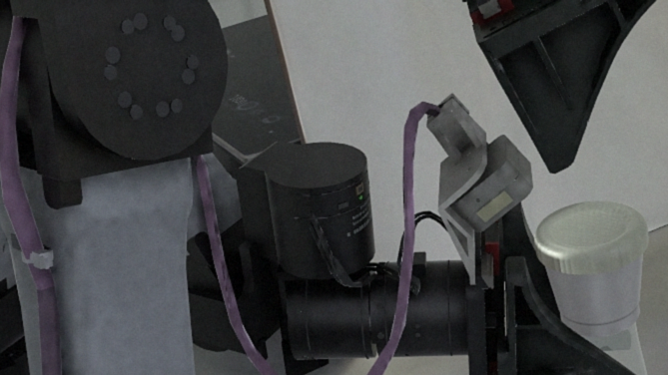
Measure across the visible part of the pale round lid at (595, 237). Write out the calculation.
Physical size ≈ 6.4 cm
Endpoints: (534, 243), (647, 232)
Size in pixels = √((647 - 534)² + (243 - 232)²) = 114 px
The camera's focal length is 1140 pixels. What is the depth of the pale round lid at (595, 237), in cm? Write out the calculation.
Depth = focal length × physical size / size in pixels = 1140 × 6.4 / 114 = 64.0 cm
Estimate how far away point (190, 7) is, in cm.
38.4
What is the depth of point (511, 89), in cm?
53.3
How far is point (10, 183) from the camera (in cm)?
38.1
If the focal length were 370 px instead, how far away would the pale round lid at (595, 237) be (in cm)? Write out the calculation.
Depth = focal length × physical size / size in pixels = 370 × 6.4 / 114 = 20.8 cm
